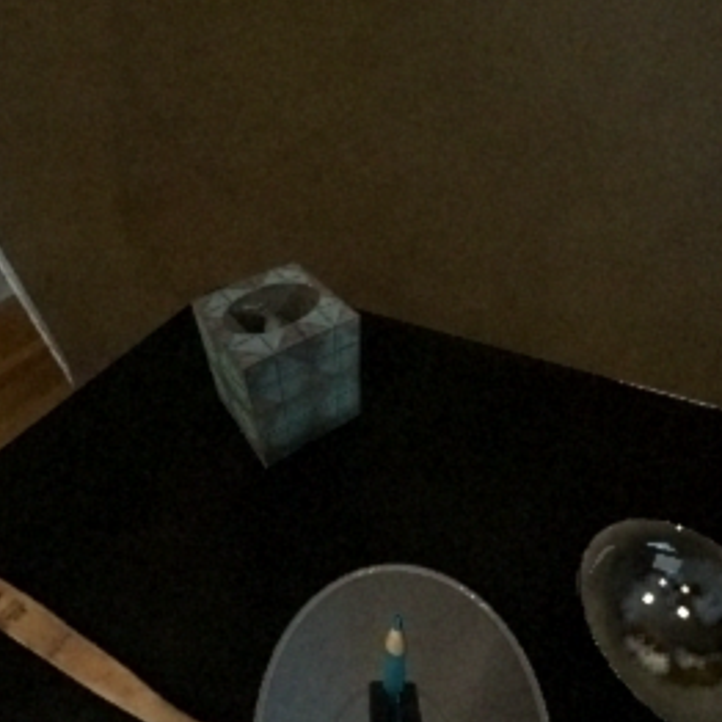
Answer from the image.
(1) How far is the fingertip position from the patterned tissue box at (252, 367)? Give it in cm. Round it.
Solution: 23 centimetres
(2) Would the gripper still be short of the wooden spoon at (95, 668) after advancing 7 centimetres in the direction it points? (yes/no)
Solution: Yes
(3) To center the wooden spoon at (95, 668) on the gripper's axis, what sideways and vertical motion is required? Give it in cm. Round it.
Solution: 19 centimetres left and 7 centimetres down
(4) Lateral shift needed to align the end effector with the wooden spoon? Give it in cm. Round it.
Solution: 19 centimetres left
